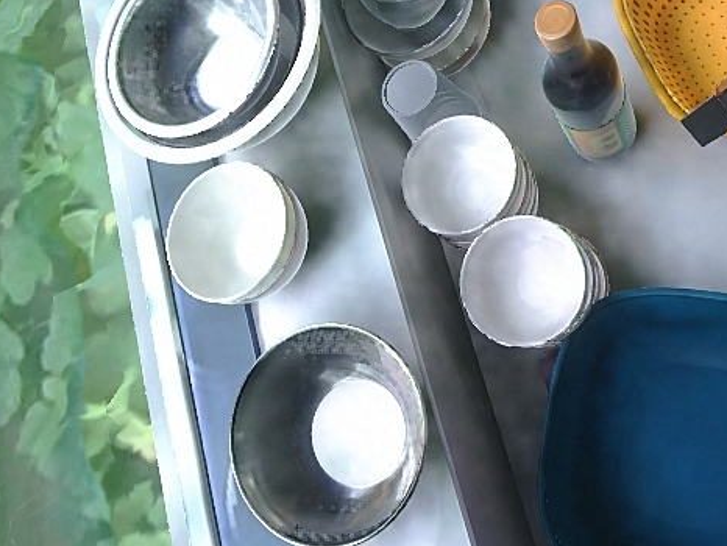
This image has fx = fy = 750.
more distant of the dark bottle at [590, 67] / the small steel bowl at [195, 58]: The small steel bowl
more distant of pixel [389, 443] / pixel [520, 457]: Pixel [520, 457]
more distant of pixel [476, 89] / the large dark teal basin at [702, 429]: Pixel [476, 89]
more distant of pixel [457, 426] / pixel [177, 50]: Pixel [177, 50]
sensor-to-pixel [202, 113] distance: 71.7 centimetres
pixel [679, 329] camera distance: 66.5 centimetres
